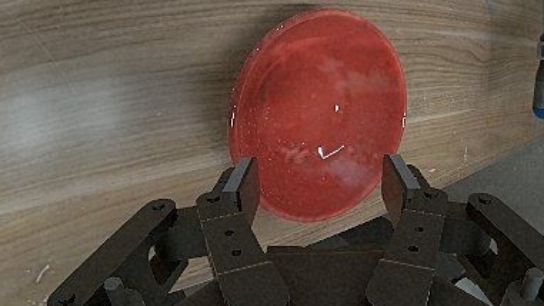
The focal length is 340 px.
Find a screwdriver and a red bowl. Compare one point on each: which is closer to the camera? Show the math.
Screwdriver: pixel (543, 90), depth ≈ 36.3 cm
Red bowl: pixel (337, 97), depth ≈ 31.4 cm
Compare the depths: 31.4 < 36.3
Closer to the camera: red bowl
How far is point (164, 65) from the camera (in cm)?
22.3
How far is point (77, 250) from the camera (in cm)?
21.2
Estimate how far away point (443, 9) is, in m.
0.379
